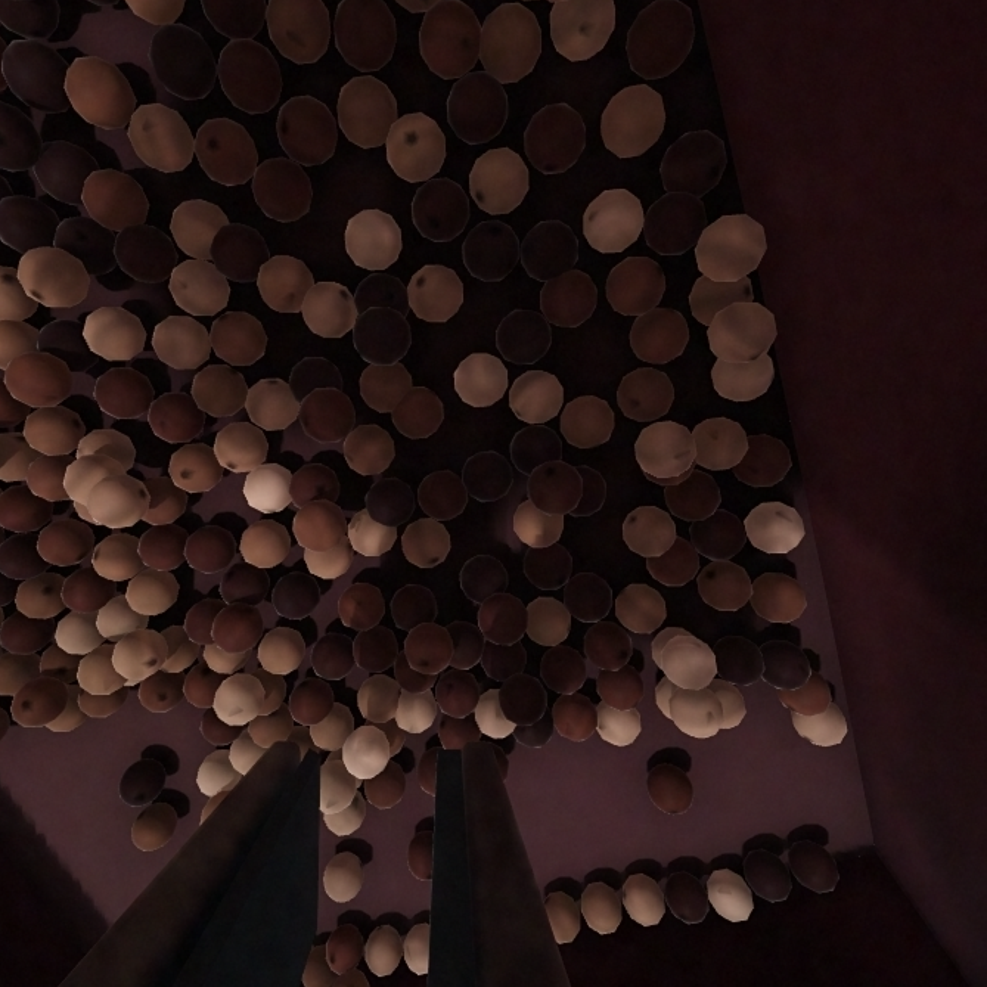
What distance lies between the bead located at x=787, y=598 and the tips of the gripper (inches)? Digits only.
Answer:
2.6
Looking at this frame, how far are the fingertips from the spot at x=772, y=729 (inches)? Digits only.
Answer:
2.9
In end-effector terms, how much left/right and up/down until the tool tip points at the spot at x=39, y=905 (inches)? Digits only. Count right and down as positive.
Answer:
(-3.2, 1.8)
I want to know how far the spot at x=39, y=905 is from the camera. Use inches. Digits only.
Answer:
4.6
